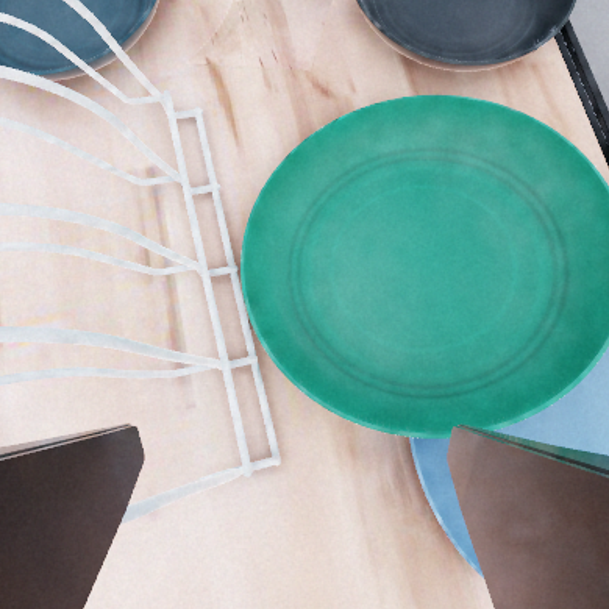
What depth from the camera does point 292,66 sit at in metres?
0.411

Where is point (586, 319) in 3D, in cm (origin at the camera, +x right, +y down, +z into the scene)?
(17.5, 0.9, 29.8)

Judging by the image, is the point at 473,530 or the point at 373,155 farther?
the point at 373,155

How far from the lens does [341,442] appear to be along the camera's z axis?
34.6cm

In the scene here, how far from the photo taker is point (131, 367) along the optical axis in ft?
1.180

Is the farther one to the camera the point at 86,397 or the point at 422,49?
the point at 422,49

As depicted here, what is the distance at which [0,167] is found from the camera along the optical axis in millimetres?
396

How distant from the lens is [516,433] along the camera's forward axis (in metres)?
0.339

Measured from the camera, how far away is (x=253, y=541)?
1.096 ft

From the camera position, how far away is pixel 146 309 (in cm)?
36.8

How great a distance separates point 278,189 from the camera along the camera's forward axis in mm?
368

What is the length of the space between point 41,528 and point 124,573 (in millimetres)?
300

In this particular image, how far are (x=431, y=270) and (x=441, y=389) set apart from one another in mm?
85

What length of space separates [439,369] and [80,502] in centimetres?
26.4

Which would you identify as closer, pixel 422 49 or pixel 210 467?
pixel 210 467

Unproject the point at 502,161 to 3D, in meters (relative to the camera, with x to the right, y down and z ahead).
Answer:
(0.149, -0.108, 0.356)

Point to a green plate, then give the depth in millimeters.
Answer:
(444, 258), 346 millimeters

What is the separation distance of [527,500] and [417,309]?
266 mm
